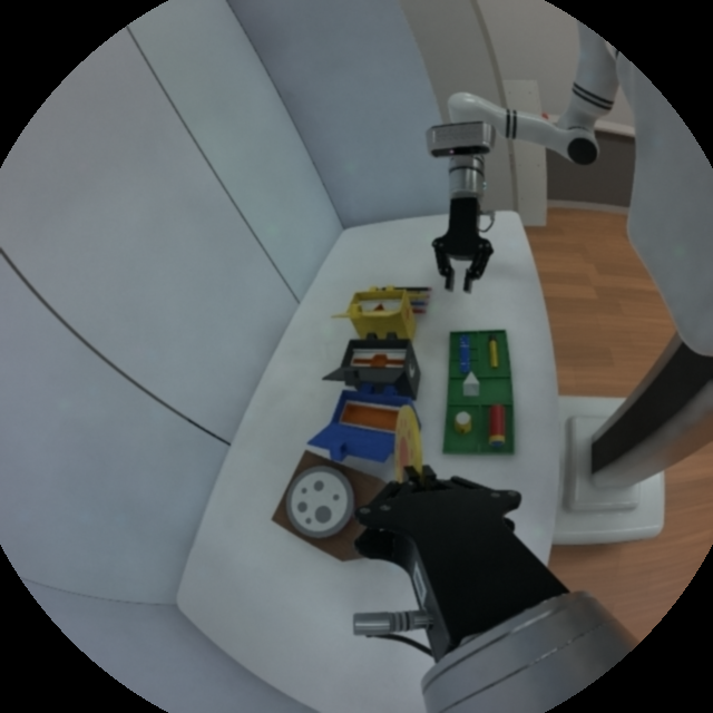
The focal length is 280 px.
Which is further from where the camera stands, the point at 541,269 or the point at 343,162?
the point at 541,269

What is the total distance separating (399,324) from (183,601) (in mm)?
718

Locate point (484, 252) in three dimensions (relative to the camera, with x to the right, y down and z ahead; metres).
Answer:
(0.176, -0.144, 0.338)

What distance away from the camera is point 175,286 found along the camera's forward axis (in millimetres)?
411

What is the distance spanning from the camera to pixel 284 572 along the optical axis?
1.116 ft

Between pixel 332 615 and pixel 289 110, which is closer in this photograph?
pixel 332 615

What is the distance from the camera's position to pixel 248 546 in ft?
1.256

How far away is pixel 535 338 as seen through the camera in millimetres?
434

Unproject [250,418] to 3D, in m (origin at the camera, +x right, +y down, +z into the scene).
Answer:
(-0.229, 0.133, 0.558)

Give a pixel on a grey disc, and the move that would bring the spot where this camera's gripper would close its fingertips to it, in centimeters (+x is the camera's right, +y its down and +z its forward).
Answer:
(318, 508), offset (-8.8, 9.5, 10.8)

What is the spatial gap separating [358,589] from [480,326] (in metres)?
0.493

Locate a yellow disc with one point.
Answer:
(409, 437)

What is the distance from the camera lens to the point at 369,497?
29.7cm

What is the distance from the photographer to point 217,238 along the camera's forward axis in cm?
48.3

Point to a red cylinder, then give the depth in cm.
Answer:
(496, 413), 36.3 cm

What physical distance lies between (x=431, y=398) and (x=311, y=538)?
0.935 ft

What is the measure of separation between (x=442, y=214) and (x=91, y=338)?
95.4cm

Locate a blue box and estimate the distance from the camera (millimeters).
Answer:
(371, 412), 387 millimeters

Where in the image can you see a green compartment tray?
(498, 383)

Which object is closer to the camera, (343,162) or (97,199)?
(97,199)

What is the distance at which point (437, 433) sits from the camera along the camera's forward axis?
0.406 meters

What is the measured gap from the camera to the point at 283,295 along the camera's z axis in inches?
26.94
